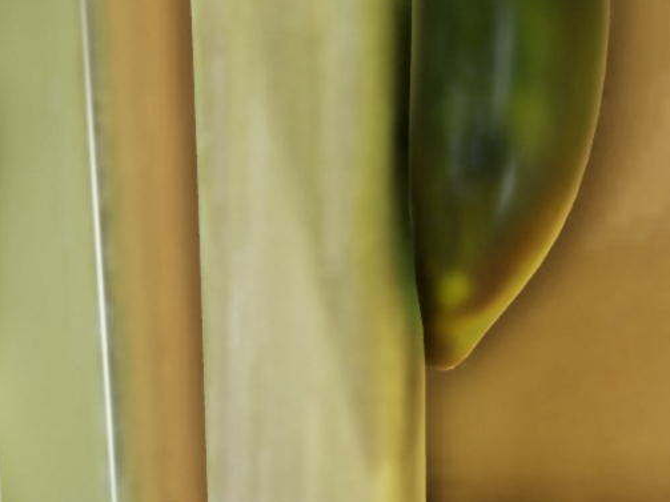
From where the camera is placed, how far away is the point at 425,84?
0.106 meters

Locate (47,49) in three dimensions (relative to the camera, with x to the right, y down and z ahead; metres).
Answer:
(-0.028, -0.019, 0.124)

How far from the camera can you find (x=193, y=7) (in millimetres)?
114

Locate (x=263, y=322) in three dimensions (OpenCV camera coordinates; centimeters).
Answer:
(-0.6, 0.6, 11.0)

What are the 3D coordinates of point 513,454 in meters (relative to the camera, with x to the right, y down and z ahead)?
(0.017, 0.020, 0.122)

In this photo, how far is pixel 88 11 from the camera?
4.79 inches

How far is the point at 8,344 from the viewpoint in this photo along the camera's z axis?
131mm

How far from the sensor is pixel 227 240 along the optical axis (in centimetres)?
11.2

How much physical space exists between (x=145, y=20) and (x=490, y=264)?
0.044 m

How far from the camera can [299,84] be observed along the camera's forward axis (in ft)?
0.352

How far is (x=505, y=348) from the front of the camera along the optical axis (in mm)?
121

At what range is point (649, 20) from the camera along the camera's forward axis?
4.36 inches

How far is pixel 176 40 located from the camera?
0.131 meters
